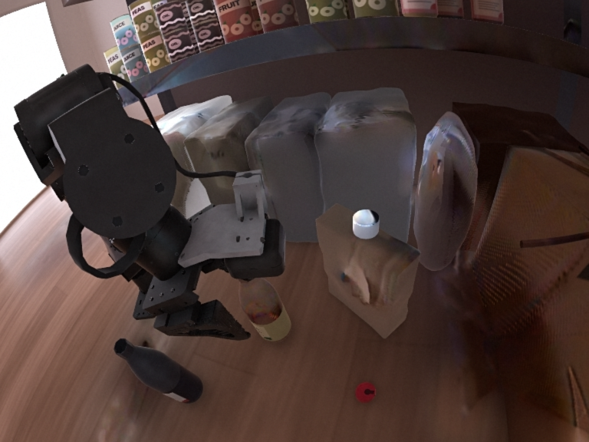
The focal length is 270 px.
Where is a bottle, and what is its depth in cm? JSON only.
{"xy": [262, 309], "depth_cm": 37.8}
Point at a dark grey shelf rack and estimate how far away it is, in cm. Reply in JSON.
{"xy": [420, 37], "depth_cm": 27.8}
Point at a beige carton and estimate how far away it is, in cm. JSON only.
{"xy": [362, 278], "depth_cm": 37.0}
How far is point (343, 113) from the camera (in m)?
0.466
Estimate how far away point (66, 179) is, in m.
0.082
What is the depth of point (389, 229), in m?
0.523
